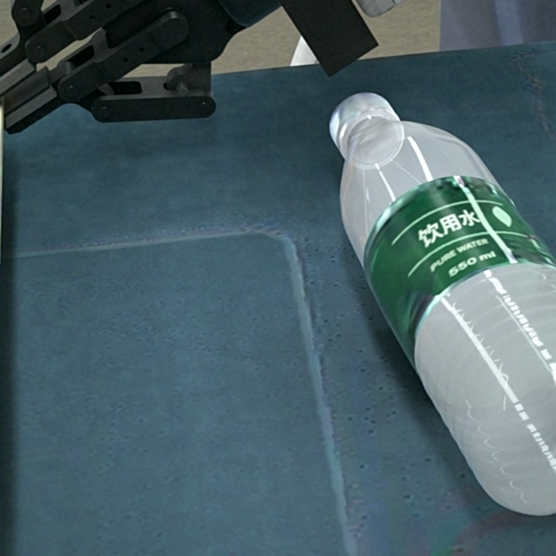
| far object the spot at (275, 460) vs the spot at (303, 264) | the spot at (303, 264) |
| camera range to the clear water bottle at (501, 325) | 378 millimeters |
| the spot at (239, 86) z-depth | 660 millimeters |
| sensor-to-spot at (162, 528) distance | 398 millimeters |
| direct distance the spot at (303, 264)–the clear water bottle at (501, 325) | 153 millimeters |
